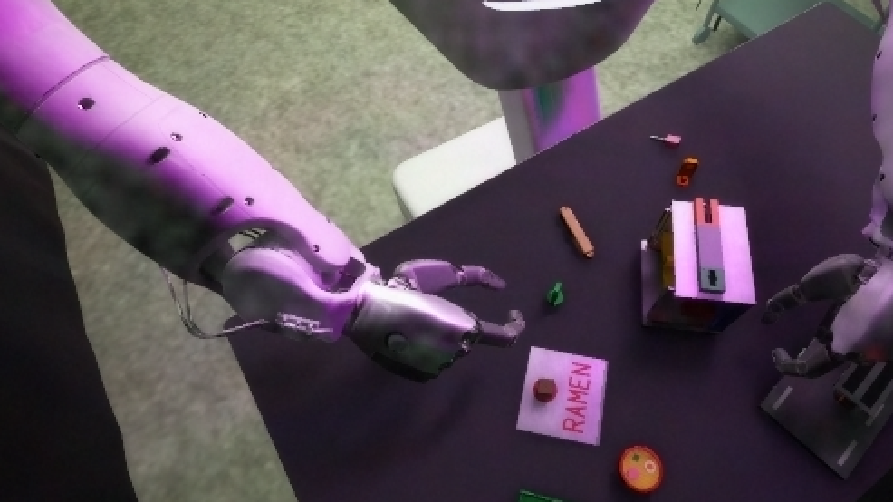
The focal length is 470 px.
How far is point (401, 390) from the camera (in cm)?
58.2
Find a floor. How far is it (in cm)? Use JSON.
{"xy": [656, 272], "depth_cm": 63.7}
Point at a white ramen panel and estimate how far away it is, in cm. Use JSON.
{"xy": [575, 415], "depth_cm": 56.4}
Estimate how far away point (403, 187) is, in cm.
135.2
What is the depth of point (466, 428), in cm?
56.2
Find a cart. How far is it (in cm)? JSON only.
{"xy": [776, 4], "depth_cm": 181.0}
